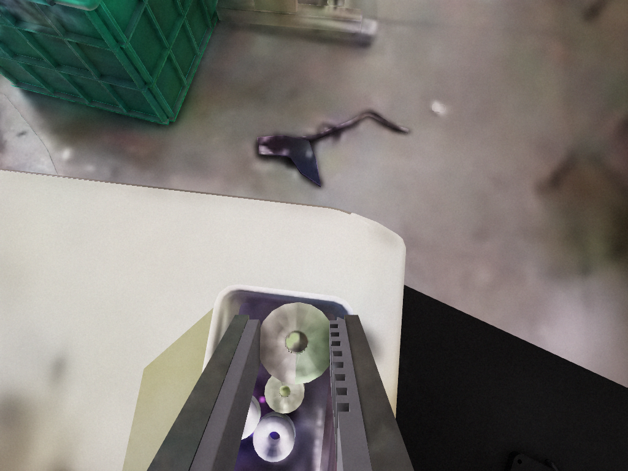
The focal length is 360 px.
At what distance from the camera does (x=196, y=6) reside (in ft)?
3.313

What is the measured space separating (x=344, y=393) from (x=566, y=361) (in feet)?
2.273

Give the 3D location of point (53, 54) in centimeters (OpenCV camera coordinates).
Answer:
(-61.9, -42.8, 85.6)

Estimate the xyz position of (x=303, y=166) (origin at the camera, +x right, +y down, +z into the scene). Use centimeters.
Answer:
(-2.8, -19.2, 100.3)

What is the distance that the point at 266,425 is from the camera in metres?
0.176

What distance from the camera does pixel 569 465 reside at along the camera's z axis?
55.8cm

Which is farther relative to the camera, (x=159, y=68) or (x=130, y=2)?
(x=159, y=68)

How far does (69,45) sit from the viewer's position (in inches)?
30.59

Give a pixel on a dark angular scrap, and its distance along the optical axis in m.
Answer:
(279, 147), 1.016 m

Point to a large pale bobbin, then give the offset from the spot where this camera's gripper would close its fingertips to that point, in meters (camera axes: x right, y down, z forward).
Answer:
(284, 333), offset (-0.003, -0.002, -0.001)

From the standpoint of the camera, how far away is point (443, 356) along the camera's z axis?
593 mm

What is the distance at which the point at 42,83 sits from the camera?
990 millimetres

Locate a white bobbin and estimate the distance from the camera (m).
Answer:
[285, 423], 0.177 m

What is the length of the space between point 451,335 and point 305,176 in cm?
57.6

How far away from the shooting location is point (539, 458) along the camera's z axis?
0.560m

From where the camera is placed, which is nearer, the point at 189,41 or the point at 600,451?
the point at 600,451

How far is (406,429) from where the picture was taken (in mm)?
567

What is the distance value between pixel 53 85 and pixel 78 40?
1.165 ft

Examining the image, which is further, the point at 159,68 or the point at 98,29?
the point at 159,68

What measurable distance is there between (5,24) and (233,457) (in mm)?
1060
